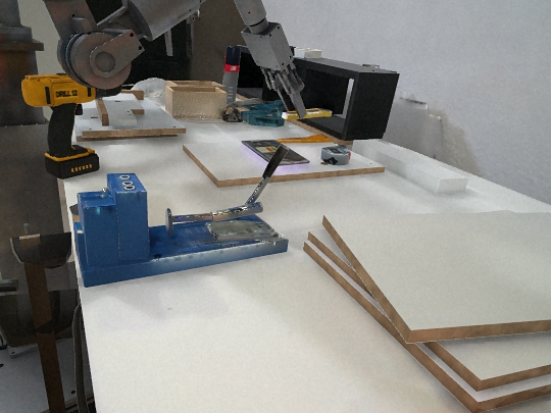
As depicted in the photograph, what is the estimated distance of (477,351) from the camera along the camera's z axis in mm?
377

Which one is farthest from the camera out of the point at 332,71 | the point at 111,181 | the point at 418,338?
the point at 332,71

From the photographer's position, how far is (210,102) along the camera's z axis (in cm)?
120.1

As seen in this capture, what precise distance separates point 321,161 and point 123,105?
557 millimetres

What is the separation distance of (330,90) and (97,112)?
69.2cm

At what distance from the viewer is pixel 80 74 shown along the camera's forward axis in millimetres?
475

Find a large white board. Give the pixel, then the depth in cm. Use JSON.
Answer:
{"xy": [411, 275], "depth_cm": 44.5}

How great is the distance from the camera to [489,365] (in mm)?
362

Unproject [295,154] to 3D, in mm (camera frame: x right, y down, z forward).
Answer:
(43, -114, 880)

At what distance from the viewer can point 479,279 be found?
0.452 m

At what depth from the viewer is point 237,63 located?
4.540 feet

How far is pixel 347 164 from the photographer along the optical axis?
2.933 feet

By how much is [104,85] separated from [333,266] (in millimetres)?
363

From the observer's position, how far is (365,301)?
45.6 cm

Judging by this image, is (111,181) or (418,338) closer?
(418,338)

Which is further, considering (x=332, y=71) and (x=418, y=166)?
(x=332, y=71)

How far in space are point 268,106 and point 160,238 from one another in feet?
2.795

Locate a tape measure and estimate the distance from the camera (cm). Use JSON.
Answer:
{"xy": [331, 154], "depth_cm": 86.8}

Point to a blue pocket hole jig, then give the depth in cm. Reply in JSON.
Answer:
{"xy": [121, 214], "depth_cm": 43.3}

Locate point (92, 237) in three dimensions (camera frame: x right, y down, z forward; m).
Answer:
(-0.197, 0.033, 0.427)
